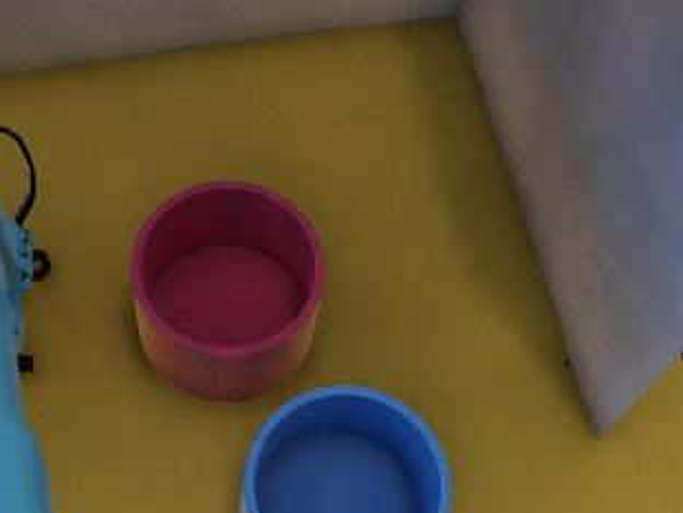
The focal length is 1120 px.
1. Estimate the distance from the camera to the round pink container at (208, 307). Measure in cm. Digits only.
50.9
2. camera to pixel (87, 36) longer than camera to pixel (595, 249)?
yes
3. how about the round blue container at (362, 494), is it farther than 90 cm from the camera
no
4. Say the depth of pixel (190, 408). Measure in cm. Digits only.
49.1
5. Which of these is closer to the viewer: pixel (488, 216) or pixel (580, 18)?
pixel (580, 18)
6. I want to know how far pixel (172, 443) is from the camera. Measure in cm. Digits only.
48.3
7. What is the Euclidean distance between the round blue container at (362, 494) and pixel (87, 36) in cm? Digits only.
25.6
